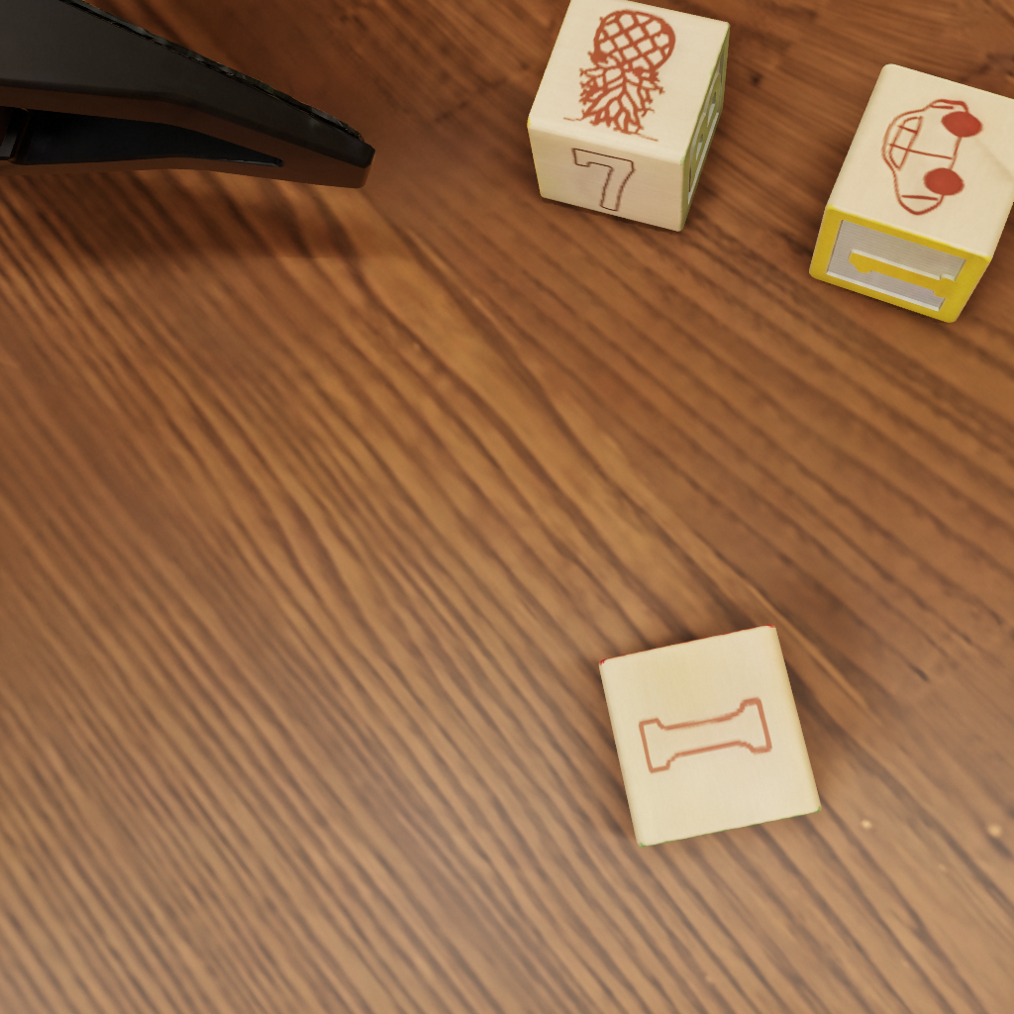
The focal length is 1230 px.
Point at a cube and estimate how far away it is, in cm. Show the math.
Pixel: (612, 88)
Edge pixels: (600, 211), (652, 5)
Span in pixels = √((652 - 600)² + (211 - 5)²) = 212 px
Real span ≈ 4.0 cm
Distance = focal length · real span / span in pixels = 1230 · 4.0 / 212 = 23.2 cm
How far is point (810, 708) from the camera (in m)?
0.23
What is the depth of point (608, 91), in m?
0.23
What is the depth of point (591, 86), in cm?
22.7
